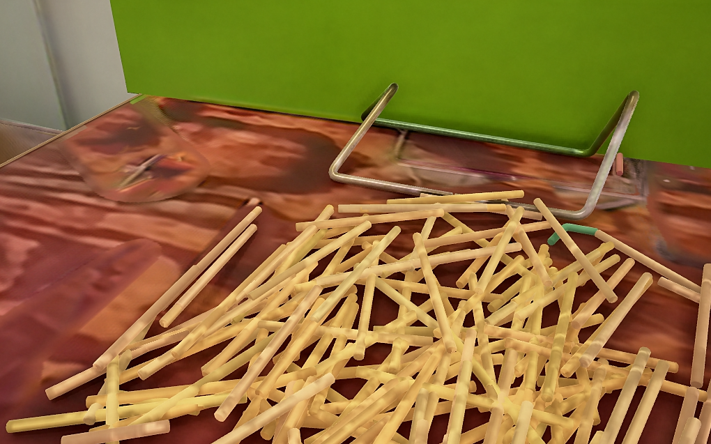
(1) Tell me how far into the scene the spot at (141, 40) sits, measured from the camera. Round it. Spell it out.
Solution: sixteen inches
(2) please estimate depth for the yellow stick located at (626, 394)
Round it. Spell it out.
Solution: eight inches
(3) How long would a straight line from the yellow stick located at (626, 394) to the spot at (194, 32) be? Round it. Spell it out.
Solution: fourteen inches
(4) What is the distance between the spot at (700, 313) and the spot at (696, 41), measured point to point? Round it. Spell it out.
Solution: seven inches
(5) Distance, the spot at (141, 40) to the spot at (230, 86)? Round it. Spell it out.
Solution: three inches
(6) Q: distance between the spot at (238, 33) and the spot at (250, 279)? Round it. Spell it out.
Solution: nine inches
